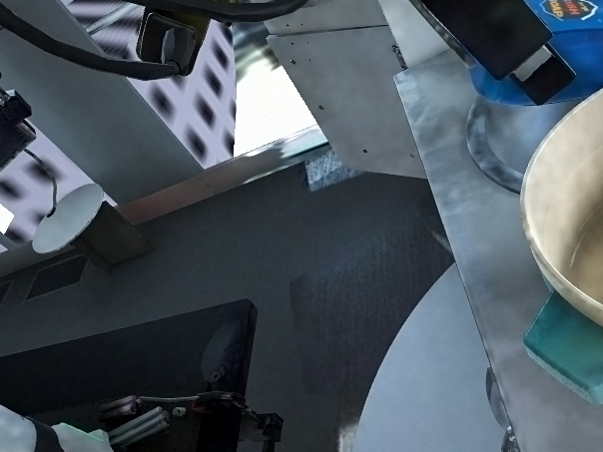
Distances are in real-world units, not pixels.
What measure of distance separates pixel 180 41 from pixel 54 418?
94.2 centimetres

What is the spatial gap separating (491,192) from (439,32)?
10.4cm

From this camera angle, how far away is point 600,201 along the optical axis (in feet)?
0.807

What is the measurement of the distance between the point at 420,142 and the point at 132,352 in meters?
0.772

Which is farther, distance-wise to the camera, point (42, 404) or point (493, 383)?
point (42, 404)

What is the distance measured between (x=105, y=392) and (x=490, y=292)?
0.842 metres

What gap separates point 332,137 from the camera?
0.987 m

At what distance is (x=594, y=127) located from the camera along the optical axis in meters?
0.223

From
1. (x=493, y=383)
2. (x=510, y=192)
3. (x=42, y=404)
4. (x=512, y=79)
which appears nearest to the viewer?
(x=512, y=79)

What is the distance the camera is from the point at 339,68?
824 millimetres

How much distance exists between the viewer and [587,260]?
23.8cm

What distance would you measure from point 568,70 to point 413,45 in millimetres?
180

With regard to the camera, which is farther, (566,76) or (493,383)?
(493,383)

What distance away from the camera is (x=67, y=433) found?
29.22 inches

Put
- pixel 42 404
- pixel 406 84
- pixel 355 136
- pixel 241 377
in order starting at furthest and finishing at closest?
1. pixel 42 404
2. pixel 355 136
3. pixel 241 377
4. pixel 406 84

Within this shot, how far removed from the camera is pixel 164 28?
0.206m

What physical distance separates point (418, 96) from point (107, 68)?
0.296m

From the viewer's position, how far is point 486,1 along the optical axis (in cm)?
21.8

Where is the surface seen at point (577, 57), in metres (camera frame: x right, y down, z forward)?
(0.133, -0.081, 0.276)

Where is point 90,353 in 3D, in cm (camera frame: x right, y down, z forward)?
(-40.5, 24.5, 104.4)

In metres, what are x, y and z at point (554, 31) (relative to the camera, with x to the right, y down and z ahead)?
(0.122, -0.094, 0.276)

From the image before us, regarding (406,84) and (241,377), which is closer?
(406,84)

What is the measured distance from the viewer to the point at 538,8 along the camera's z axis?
0.285 meters
